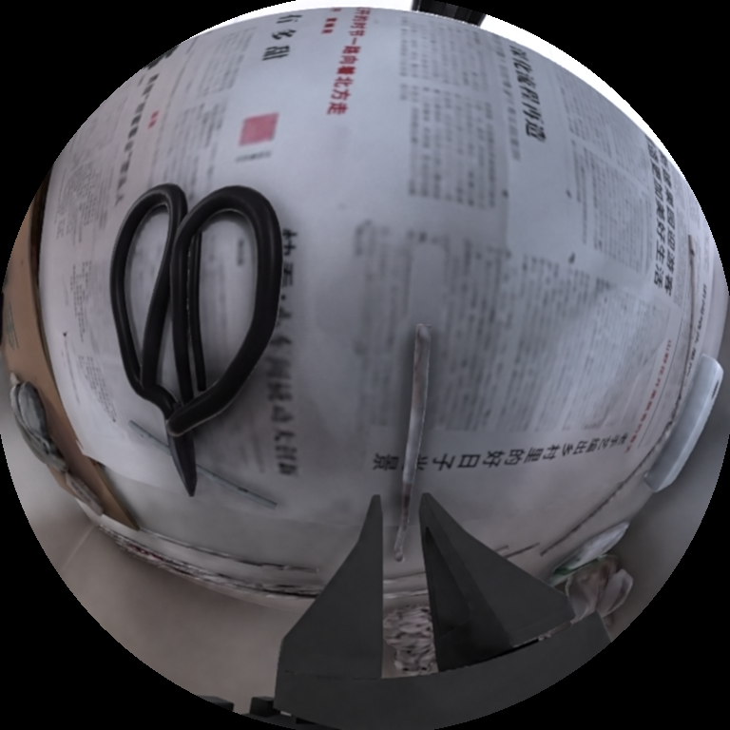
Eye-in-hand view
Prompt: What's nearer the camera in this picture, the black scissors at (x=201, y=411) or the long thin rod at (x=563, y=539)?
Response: The black scissors.

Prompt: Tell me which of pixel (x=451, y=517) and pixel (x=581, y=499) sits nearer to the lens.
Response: Pixel (x=451, y=517).

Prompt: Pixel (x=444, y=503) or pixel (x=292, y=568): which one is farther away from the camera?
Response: Pixel (x=292, y=568).

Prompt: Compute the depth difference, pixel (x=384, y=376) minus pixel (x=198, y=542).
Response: -5.7 cm.

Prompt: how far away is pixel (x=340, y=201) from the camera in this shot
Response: 7.2 cm.

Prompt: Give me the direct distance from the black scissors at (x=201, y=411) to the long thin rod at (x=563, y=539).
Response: 29.2 cm.

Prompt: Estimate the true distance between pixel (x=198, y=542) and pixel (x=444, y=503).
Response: 20.6 cm.

